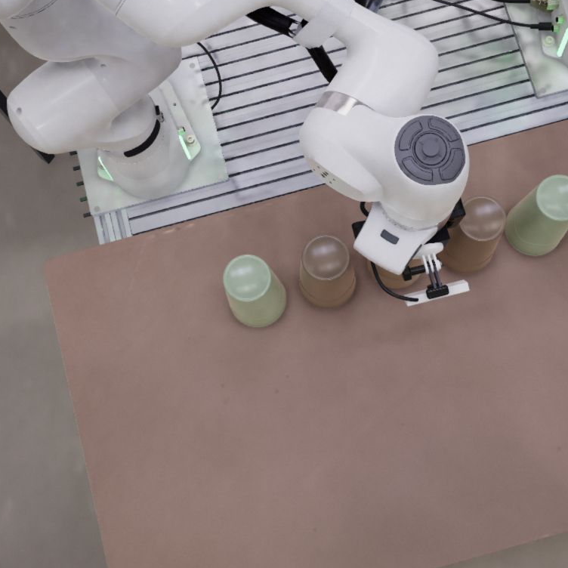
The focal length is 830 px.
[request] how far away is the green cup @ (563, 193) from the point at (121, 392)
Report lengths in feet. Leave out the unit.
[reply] 2.3
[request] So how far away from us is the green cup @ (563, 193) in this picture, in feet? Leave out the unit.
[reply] 3.7
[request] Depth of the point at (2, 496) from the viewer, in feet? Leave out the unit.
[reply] 7.0
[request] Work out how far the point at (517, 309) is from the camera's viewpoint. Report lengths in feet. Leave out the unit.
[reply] 4.1
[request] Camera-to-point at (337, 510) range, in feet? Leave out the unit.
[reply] 4.0
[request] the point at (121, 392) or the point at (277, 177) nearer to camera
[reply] point at (121, 392)
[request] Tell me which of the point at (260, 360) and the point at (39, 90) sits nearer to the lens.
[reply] point at (39, 90)
